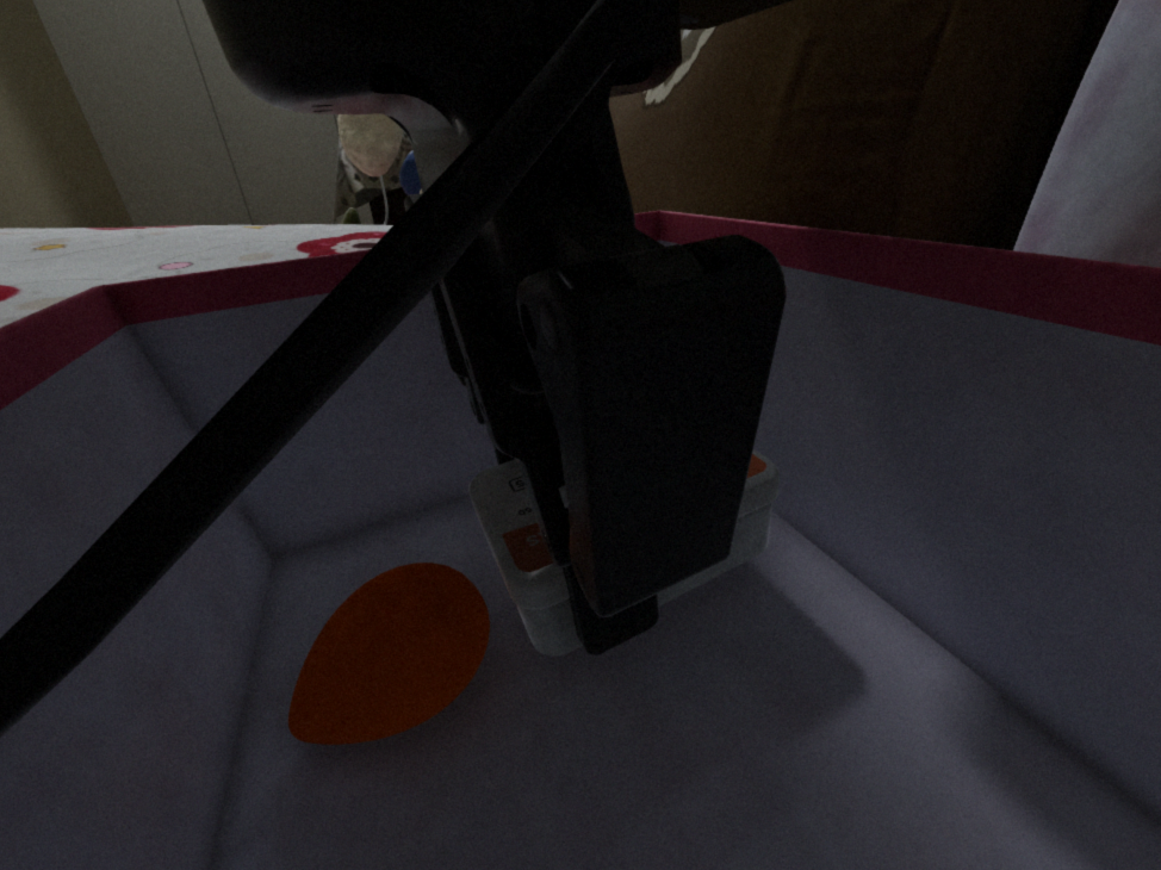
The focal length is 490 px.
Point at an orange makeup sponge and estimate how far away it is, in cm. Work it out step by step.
Pixel: (422, 665)
Opposite edges: (334, 611), (437, 713)
Apparent size = sqrt((437 - 334)^2 + (713 - 611)^2) = 145 px
Physical size: about 3.7 cm
Depth = focal length * physical size / apparent size = 490 * 3.7 / 145 = 12.5 cm
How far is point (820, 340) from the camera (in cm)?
15.5
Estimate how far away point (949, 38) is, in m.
0.168
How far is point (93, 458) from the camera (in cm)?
11.9
